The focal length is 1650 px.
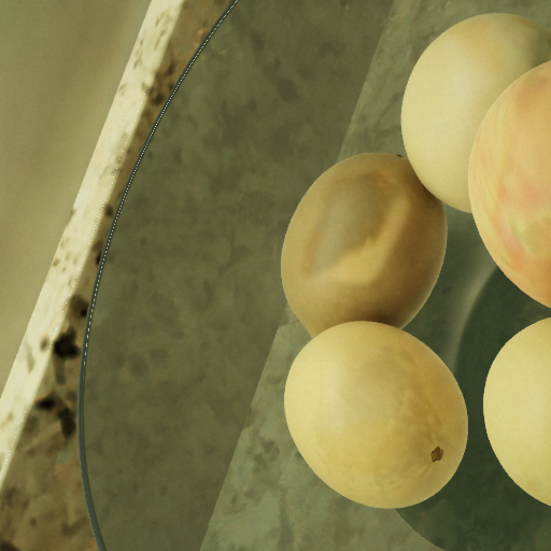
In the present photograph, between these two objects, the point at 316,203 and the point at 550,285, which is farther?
the point at 316,203

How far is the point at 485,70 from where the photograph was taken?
1.769 feet

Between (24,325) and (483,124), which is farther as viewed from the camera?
(24,325)

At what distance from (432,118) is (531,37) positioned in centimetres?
4.2

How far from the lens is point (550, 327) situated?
494mm

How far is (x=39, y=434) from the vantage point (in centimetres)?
61.8

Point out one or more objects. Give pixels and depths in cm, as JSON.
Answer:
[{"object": "pale yellow oval food", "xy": [385, 455], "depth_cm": 52.9}]

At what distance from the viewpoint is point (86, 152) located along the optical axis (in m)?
0.65

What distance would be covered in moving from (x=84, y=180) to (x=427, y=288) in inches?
5.89

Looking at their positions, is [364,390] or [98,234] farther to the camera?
[98,234]

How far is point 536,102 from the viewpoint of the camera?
47.9cm

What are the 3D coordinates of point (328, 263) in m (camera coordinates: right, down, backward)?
(0.018, -0.004, -0.566)

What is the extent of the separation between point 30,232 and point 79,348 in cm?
4.8

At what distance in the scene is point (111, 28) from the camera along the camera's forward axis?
649 mm

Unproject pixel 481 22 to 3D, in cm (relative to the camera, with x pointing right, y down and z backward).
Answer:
(6.9, -8.5, -55.2)

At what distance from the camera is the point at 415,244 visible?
0.57 meters

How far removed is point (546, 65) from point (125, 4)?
21.5 cm

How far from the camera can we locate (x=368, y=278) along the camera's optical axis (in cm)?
56.4
